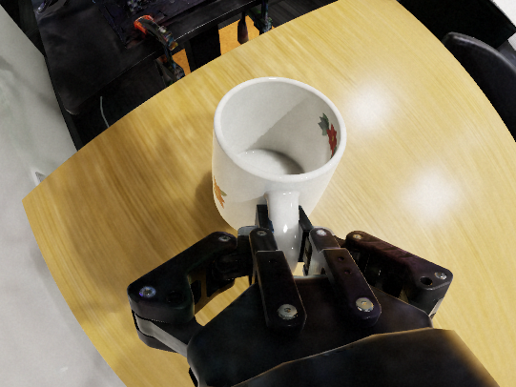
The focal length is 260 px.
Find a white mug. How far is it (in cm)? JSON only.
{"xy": [258, 162], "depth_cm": 26.3}
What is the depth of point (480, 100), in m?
0.35
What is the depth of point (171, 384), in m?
0.21
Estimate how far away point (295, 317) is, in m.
0.06
